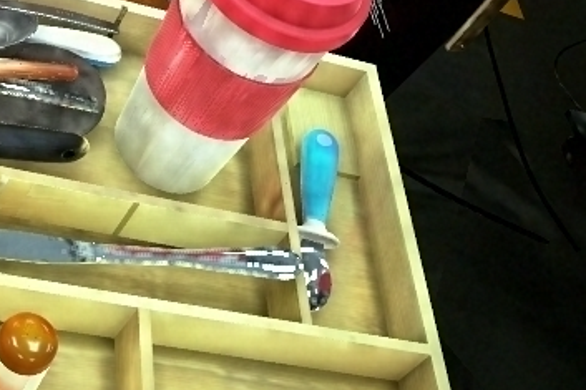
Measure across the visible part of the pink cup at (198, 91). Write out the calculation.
Physical span ≈ 7.5 cm
Edge pixels: (146, 56), (258, 132)
Apparent span = √((258 − 146)² + (132 − 56)²) = 135 px
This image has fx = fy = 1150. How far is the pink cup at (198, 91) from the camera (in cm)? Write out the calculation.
Distance = focal length × physical span ÷ apparent span = 1150 × 7.5 ÷ 135 = 63.9 cm
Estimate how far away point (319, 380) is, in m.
0.643
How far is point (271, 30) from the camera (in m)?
0.560
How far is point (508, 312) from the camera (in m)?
1.617
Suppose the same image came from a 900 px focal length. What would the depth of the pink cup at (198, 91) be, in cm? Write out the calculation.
Distance = focal length × physical span ÷ apparent span = 900 × 7.5 ÷ 135 = 50.0 cm
